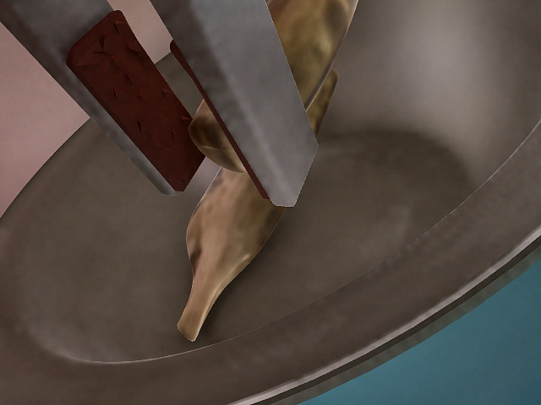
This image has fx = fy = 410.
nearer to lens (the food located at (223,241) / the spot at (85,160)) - the food located at (223,241)
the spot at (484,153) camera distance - 122 mm
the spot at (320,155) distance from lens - 172 mm
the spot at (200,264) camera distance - 140 mm
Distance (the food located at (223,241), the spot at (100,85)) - 71 mm
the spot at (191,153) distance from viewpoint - 105 mm
